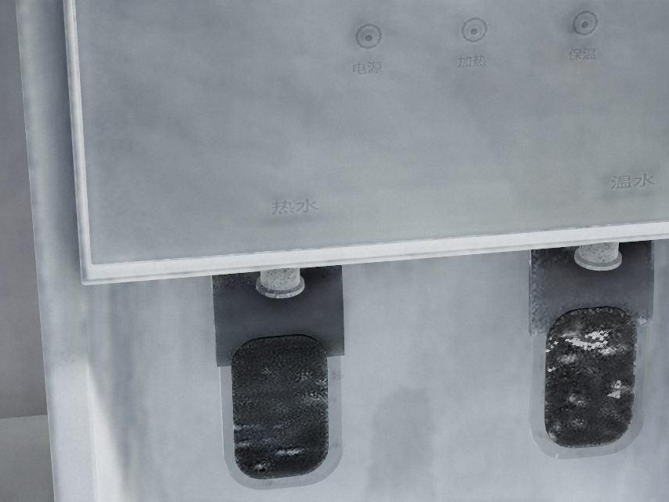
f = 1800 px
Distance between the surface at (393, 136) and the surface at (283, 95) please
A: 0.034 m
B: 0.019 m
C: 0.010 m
A: 0.034 m
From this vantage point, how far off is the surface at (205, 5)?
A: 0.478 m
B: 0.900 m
A: 0.478 m
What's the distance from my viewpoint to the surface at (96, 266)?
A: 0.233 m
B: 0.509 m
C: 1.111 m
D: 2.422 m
B: 0.509 m
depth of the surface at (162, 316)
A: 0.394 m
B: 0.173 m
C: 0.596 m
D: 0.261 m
C: 0.596 m
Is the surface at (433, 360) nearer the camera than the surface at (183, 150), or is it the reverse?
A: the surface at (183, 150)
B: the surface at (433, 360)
A: the surface at (183, 150)
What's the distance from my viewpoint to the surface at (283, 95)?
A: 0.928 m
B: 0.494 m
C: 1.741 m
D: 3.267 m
B: 0.494 m
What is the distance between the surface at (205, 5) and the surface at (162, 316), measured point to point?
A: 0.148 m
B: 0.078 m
A: 0.148 m
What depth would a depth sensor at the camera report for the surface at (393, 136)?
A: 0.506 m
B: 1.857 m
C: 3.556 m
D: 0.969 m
A: 0.506 m
